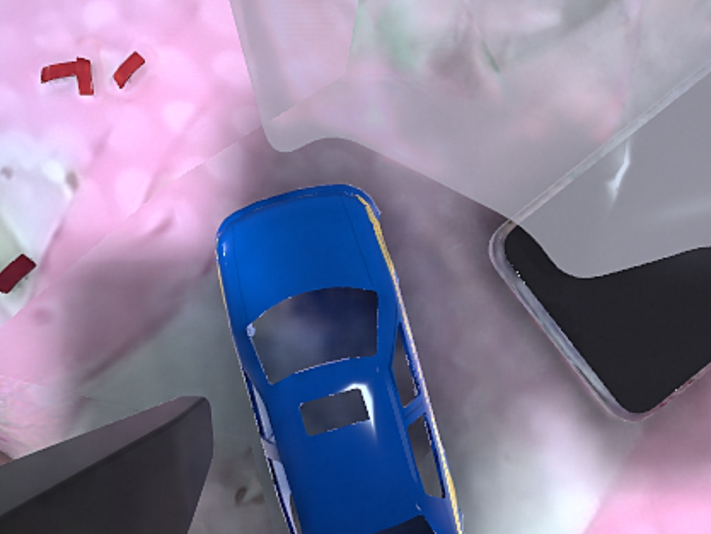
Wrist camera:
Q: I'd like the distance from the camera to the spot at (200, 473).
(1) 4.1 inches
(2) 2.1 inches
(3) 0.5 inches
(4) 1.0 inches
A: (1) 4.1 inches
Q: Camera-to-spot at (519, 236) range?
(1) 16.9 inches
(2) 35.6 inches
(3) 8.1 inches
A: (3) 8.1 inches
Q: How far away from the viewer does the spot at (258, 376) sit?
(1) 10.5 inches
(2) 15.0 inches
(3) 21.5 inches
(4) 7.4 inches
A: (4) 7.4 inches
